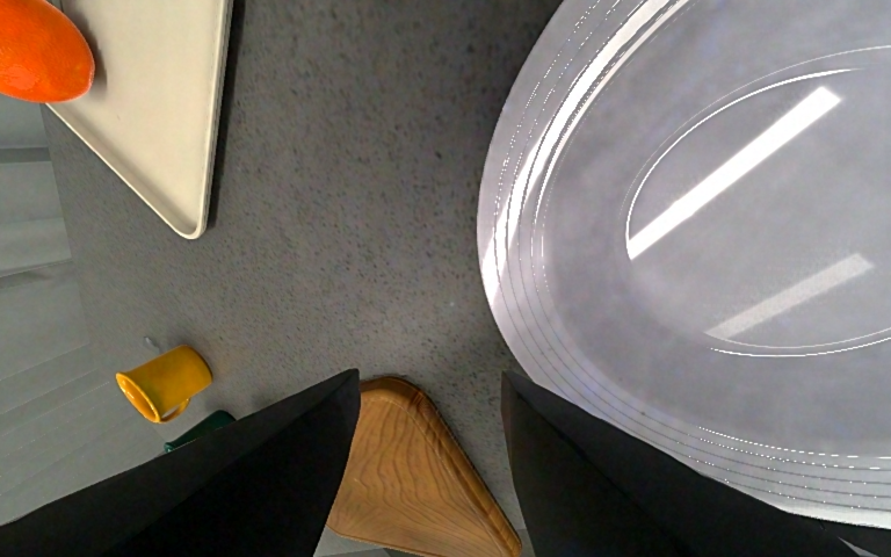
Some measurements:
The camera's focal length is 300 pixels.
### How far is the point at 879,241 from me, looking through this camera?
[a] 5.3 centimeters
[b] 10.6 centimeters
[b]

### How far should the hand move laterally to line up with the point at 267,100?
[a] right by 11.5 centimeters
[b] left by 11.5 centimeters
[b]

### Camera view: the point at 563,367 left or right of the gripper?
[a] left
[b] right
[b]

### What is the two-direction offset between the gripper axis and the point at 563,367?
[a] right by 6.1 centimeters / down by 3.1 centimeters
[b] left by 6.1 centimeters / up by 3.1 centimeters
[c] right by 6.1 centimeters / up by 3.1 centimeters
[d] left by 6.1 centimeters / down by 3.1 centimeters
[a]

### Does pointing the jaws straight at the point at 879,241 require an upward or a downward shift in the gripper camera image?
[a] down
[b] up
[b]

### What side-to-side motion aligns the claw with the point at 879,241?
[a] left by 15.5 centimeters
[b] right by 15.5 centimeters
[b]

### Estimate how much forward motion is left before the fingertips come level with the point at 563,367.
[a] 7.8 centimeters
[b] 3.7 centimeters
[a]

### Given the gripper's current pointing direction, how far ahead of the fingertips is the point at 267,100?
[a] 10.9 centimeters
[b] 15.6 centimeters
[b]

